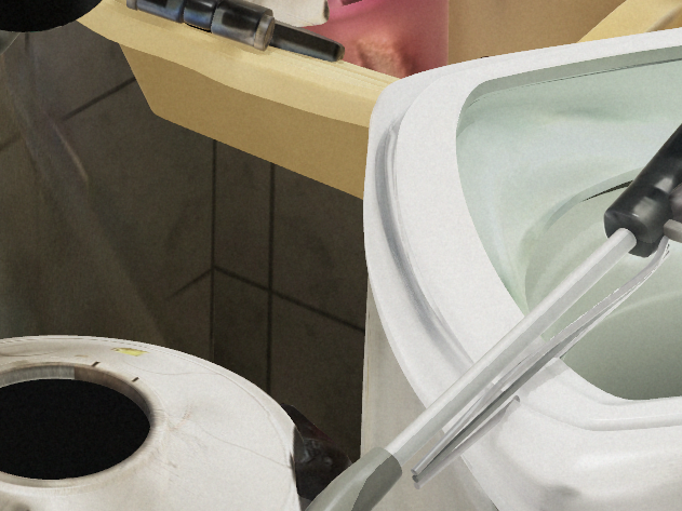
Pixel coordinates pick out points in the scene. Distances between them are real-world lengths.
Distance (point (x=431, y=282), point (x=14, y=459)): 0.79 m
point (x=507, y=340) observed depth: 1.74 m
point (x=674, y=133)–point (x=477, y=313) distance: 0.20 m
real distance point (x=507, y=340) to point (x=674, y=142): 0.22 m
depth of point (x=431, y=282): 1.85 m
